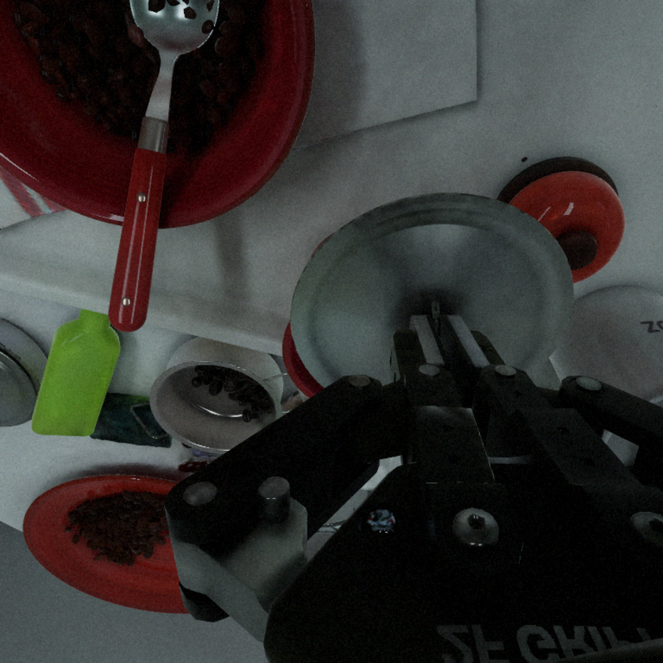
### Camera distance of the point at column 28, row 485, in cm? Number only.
48.7

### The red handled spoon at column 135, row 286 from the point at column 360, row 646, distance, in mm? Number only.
207

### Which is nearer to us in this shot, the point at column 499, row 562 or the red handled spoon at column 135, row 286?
point at column 499, row 562

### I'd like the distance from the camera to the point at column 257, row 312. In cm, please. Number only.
33.8

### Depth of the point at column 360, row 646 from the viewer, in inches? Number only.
2.5

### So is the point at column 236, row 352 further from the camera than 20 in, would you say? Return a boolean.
False

